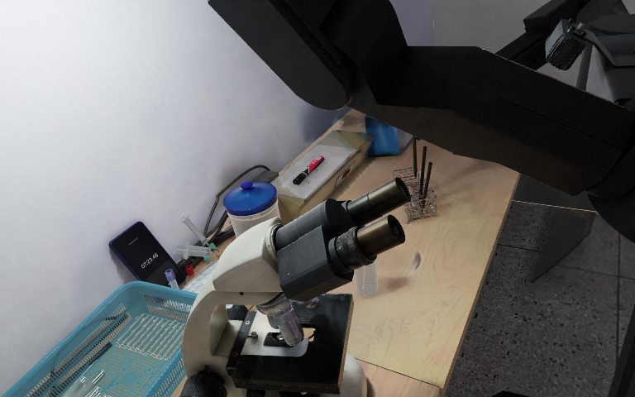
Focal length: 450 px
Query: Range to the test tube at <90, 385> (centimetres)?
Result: The depth is 72.7 cm.
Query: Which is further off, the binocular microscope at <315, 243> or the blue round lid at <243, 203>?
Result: It's the blue round lid.
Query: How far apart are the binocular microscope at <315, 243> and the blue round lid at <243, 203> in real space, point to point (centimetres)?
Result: Best guess: 50.4 cm.
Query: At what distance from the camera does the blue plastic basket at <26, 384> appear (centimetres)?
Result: The camera is 70.1 cm from the blue plastic basket at <26, 384>.
